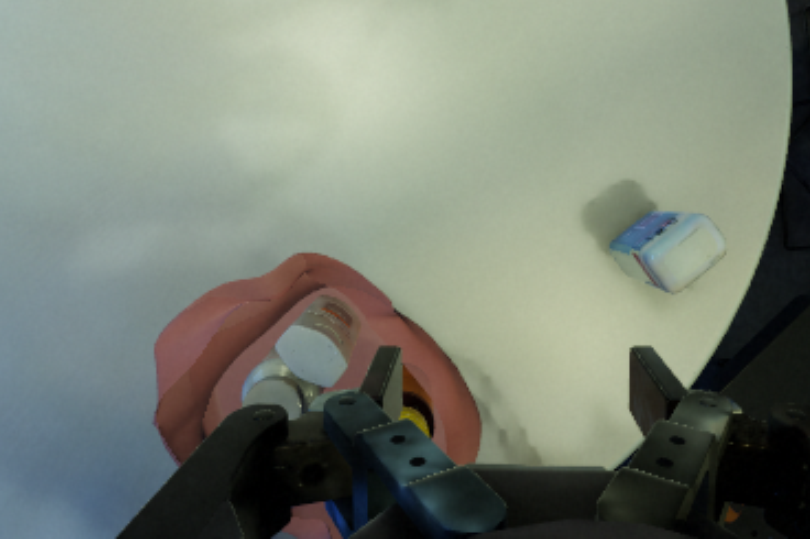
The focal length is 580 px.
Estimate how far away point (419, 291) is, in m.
0.50
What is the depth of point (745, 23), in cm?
53.6
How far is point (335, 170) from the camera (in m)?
0.49
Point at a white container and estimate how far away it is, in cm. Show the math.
Location: (340, 306)
Edges: (315, 300), (360, 331)
Apparent size = sqrt((360 - 315)^2 + (331 - 300)^2) = 55 px
Physical size: about 4.4 cm
Depth = focal length * physical size / apparent size = 580 * 4.4 / 55 = 46.4 cm
